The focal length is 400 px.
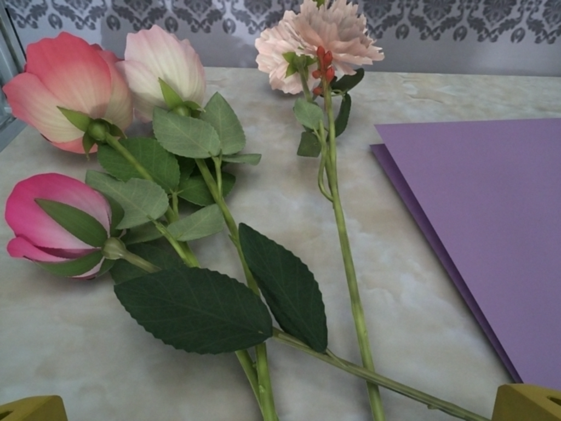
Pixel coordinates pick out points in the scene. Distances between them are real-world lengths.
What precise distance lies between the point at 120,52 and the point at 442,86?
34.6 centimetres

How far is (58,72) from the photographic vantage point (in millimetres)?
257

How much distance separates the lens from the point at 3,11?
39.6 cm

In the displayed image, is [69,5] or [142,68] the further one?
[69,5]

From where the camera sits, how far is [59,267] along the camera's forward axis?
0.615ft

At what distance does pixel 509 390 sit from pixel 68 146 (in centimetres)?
28.9

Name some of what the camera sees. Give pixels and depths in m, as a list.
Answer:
- pink flower (97, 111): 0.268 m
- pale pink rose (163, 98): 0.288 m
- magenta rose (195, 312): 0.163 m
- peach flower (290, 68): 0.363 m

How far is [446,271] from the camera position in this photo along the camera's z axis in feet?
0.740

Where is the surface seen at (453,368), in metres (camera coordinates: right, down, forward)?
(0.079, 0.073, 0.182)

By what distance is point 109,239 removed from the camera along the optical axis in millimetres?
197

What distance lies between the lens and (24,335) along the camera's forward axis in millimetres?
191

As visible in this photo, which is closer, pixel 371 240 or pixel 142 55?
pixel 371 240

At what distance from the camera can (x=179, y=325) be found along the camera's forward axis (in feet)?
0.507

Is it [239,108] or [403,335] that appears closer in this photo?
[403,335]

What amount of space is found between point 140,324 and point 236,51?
0.351 meters

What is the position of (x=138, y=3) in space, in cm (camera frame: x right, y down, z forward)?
(-14.3, -20.8, 40.0)

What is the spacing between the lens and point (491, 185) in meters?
0.263

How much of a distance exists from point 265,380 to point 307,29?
0.235m
